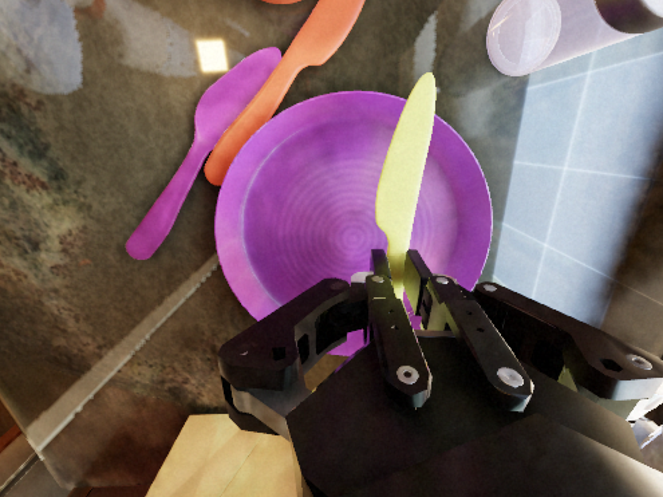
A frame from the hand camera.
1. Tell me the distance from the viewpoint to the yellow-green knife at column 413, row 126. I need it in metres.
0.138 m.
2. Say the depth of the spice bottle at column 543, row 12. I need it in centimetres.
It's roughly 12.1 cm from the lens.
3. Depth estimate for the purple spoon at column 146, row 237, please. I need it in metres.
It's 0.213 m away.
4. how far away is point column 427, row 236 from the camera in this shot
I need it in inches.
Estimated at 8.2 in.
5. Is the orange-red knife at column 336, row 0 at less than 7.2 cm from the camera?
nope
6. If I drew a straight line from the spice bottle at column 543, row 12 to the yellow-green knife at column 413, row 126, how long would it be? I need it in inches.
Around 2.7 in.
